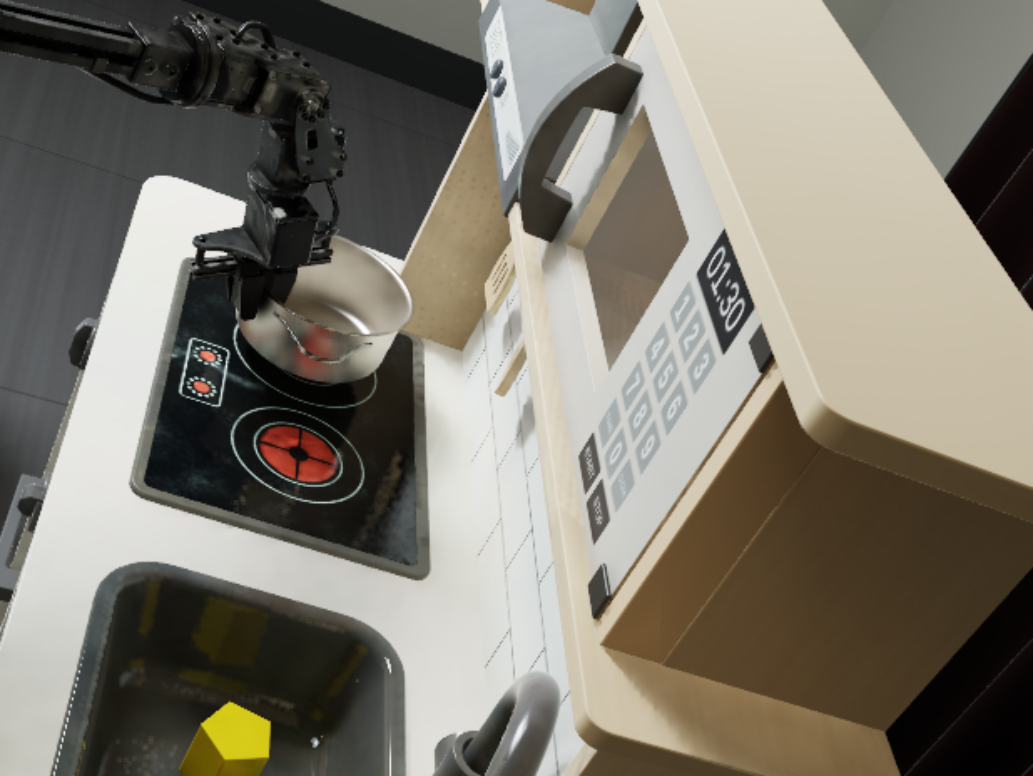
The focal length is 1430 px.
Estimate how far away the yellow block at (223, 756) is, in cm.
76.3
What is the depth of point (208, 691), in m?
0.830
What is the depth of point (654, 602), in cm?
47.5
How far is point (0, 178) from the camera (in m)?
2.086
